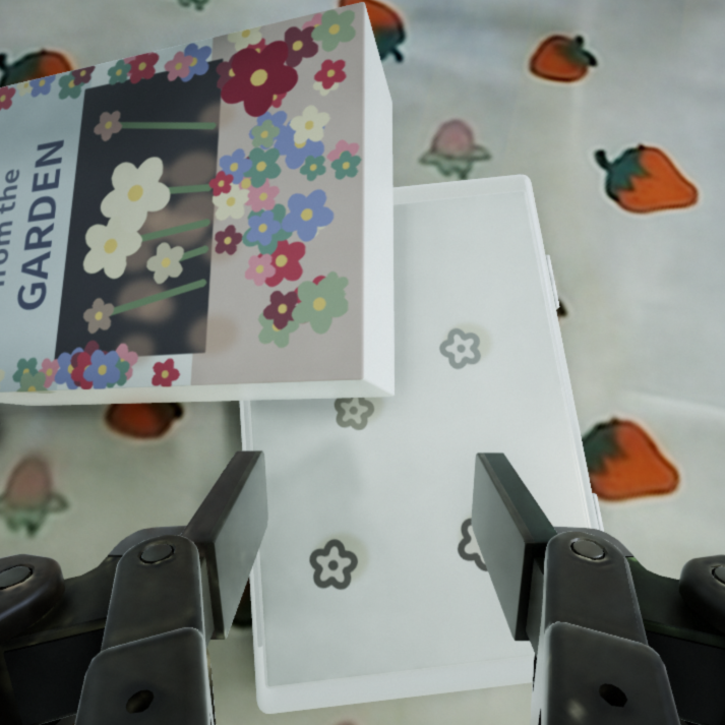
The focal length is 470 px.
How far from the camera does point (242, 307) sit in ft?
0.463

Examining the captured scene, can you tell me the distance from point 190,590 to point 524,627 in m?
0.059

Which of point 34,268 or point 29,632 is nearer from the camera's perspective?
point 29,632

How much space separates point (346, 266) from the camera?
0.135 meters

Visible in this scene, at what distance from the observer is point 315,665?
0.165 meters

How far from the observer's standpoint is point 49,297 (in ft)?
0.529

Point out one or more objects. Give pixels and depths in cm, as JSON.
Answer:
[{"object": "floral box", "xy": [174, 233], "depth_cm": 15.2}]

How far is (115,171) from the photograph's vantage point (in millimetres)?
163

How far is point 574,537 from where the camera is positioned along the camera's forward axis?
0.075 meters

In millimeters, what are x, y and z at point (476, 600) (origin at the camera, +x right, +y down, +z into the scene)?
(42, 87, 169)

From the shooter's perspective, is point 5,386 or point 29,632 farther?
point 5,386

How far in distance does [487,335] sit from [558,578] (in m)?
0.132

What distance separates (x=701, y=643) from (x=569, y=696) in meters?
0.034

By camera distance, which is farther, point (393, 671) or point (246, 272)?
point (393, 671)

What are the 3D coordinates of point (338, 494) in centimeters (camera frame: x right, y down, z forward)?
(-0.9, 5.0, 17.7)

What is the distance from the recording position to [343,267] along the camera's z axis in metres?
0.135

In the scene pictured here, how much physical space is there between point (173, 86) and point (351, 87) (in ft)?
0.214

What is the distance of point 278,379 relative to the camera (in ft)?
0.439
